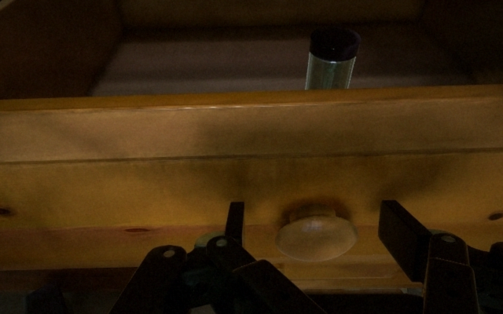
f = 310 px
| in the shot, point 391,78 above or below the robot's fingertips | above |
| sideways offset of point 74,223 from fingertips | 13.7 centimetres to the left |
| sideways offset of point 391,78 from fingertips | 13.9 centimetres to the right |
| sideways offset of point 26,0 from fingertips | 23.7 centimetres to the left |
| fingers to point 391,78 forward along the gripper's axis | 24.3 centimetres |
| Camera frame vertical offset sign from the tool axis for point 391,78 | up |
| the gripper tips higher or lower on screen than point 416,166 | lower |
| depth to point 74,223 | 18.3 centimetres |
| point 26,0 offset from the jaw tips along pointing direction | 14.9 centimetres |
